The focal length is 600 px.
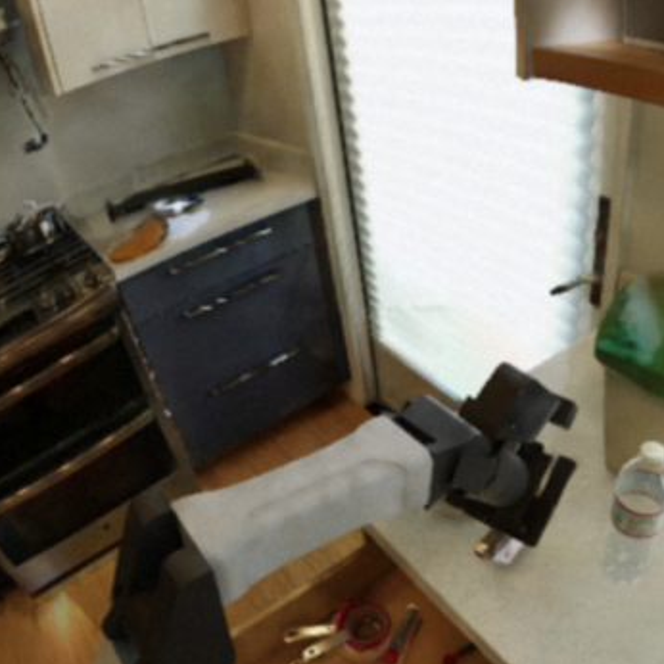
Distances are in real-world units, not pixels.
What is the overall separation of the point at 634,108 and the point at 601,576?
72.3 cm

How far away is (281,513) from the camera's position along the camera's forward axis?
37.3 centimetres

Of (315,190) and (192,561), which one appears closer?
(192,561)

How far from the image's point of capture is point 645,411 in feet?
2.117

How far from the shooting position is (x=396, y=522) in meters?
0.747

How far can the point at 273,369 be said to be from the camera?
2.111 m

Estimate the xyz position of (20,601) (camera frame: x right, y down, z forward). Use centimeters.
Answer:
(-114.9, 89.6, 181.1)

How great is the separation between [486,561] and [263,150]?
1788mm

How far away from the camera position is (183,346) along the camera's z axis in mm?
1863

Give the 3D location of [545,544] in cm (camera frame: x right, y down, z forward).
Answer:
(26.5, 25.7, 67.7)

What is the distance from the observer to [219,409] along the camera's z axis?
6.700 ft

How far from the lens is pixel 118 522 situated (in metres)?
1.866

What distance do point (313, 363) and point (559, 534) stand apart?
1.568 m

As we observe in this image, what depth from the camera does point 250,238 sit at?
1815 mm

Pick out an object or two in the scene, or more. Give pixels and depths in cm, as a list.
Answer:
- drawer [296,225]: 193.5 cm
- oven door [22,530]: 165.1 cm

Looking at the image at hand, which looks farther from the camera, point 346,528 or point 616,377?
point 616,377

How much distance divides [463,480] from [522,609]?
0.921 ft
